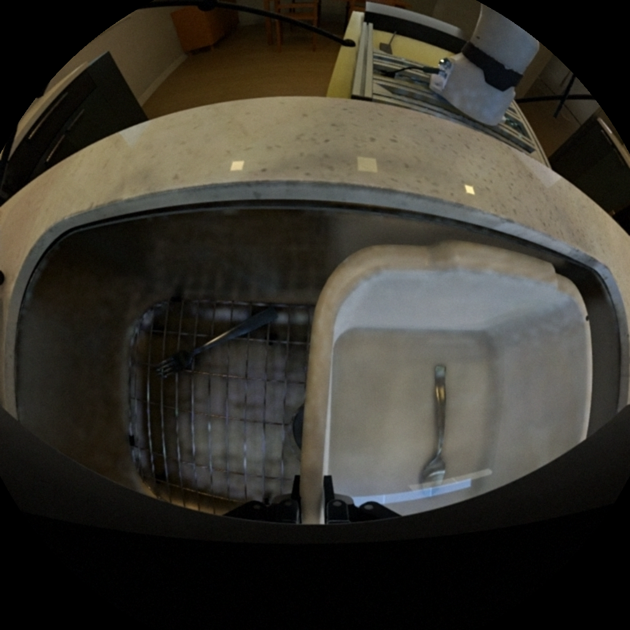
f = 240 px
Input: For the log: distance between the fork near 184,355 and pixel 406,120?
1) 1038mm
2) 367mm
3) 618mm
Output: 2)
Input: Work out how far the fork near 184,355 is from the camera's viewpoint.
1) 138mm
2) 205mm
3) 454mm
4) 305mm
Output: 4)
Input: camera to pixel 327,389 distance pls
1) 203mm
2) 94mm
3) 64mm
4) 138mm
Output: 4)
Input: what's the real distance the metal sink grid near 269,341 to pixel 459,233
1) 139mm
2) 475mm
3) 257mm
4) 75mm
Output: 3)
